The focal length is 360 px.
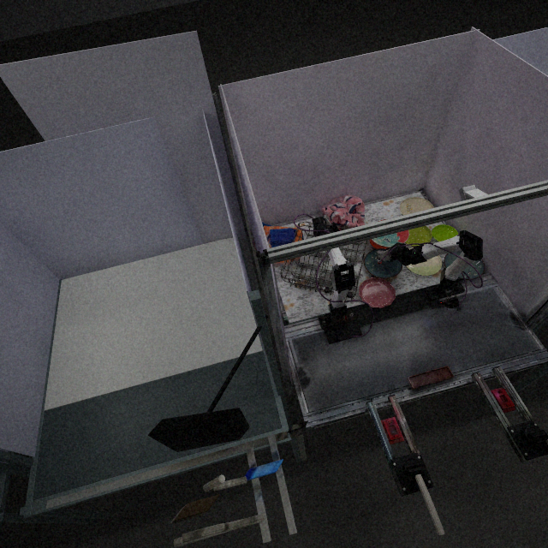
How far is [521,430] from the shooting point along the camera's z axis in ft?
4.85

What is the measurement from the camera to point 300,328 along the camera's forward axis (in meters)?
1.91

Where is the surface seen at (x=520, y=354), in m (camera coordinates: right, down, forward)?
(1.185, 0.385, 1.714)

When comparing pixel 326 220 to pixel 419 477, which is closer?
pixel 419 477

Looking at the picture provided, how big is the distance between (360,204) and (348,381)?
1.09m

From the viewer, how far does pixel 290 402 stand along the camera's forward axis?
193.1 cm

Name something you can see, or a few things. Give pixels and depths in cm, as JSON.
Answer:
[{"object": "pink plate", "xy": [378, 294], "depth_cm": 196.4}, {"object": "reddish brown tray", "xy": [416, 378], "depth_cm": 168.7}]

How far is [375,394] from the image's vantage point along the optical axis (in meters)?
1.74

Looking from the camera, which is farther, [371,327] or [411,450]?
[371,327]

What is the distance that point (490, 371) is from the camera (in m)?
1.68

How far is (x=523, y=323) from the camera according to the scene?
5.945 feet

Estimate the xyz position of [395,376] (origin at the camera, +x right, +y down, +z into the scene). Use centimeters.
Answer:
(58.2, 49.1, 171.0)

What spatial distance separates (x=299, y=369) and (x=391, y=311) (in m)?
0.59

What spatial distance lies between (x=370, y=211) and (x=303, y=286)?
0.73 meters

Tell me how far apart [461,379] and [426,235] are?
0.89 m

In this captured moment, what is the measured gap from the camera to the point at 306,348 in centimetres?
183.6

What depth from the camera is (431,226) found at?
222.2 cm

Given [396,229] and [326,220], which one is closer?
[396,229]
